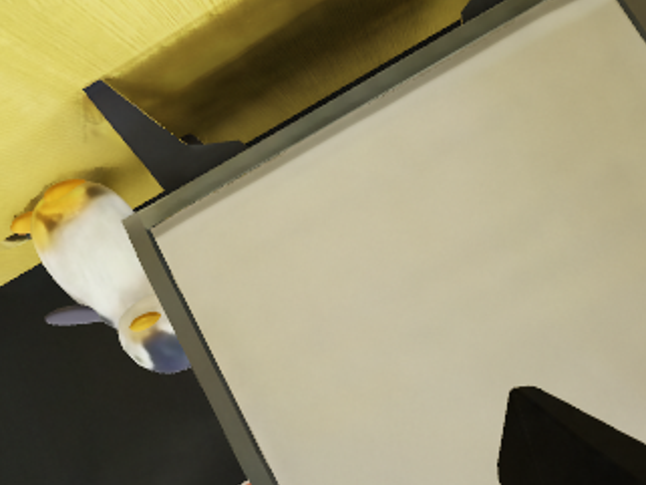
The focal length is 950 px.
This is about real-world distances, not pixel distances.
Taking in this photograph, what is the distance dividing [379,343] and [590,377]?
136 millimetres

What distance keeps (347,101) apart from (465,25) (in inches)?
3.83

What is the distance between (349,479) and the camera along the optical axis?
0.681 meters

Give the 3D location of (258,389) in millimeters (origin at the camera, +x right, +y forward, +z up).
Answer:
(-48, 692, -105)

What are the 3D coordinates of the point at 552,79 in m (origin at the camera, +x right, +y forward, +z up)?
(0.152, 0.679, 0.112)

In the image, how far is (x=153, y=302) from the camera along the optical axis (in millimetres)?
933

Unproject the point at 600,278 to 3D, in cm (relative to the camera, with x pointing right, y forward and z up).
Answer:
(17.8, 66.7, -2.3)

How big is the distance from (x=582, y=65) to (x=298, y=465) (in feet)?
1.105

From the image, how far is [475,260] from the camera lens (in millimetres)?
678

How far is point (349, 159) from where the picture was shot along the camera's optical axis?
694 millimetres

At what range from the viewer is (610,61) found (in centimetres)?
67.8

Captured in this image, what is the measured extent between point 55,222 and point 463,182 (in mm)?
435

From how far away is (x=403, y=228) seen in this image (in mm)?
686

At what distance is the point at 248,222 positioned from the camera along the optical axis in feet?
2.302

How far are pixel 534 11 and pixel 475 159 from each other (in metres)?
0.109

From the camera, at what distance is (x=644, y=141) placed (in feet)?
2.196

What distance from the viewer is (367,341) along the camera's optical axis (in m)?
0.685
